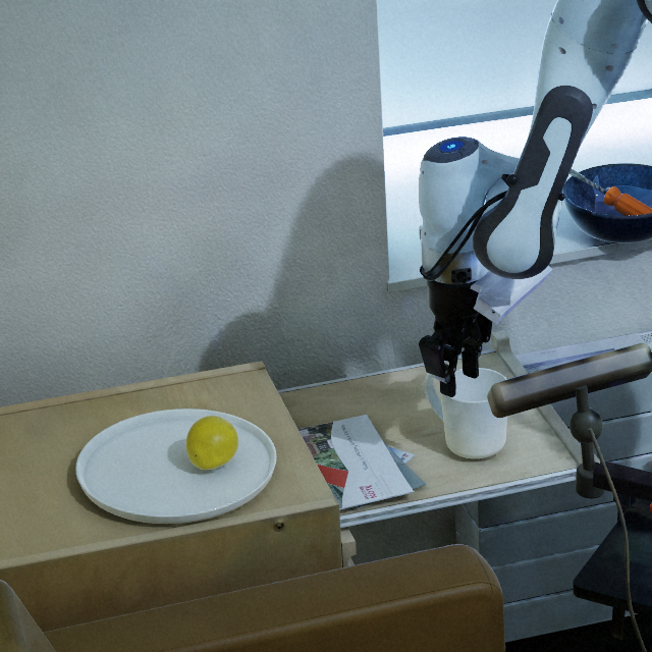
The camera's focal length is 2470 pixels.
Can you tell how far the orange screwdriver at (614,195) is from the camera in m? Digits only.
Answer:
3.69
Range to point (64,127) in m? Digits only.
Answer:
3.38
Depth of the yellow lemon at (208,452) from the viewer in m? Digits only.
Answer:
3.22
Farther one, point (597,107) or point (288,105)?
Answer:
point (288,105)
depth from camera for point (614,53)
Give it in m. Digits only.
Answer:
2.91
